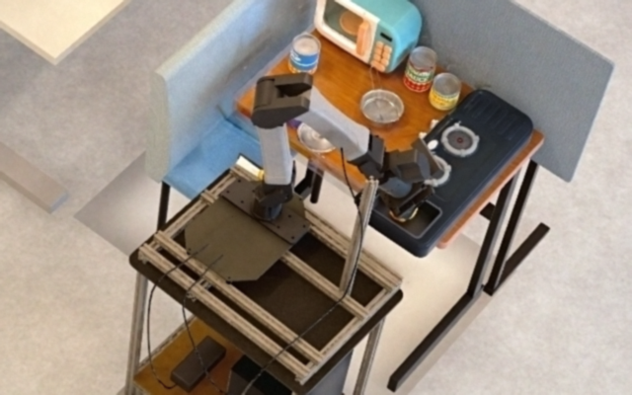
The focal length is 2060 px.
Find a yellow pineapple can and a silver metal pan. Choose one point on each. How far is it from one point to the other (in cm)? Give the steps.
Yellow pineapple can: at (439, 89), depth ≈ 469.4 cm
Silver metal pan: at (384, 106), depth ≈ 470.6 cm
Offset in the image plane ≈ 13.1 cm
Depth offset = 470.6 − 469.4 = 1.2 cm
Total distance = √(offset in the image plane² + depth offset²) = √(13.1² + 1.2²) = 13.2 cm
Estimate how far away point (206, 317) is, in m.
4.364
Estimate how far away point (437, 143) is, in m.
4.610
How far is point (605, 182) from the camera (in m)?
5.547
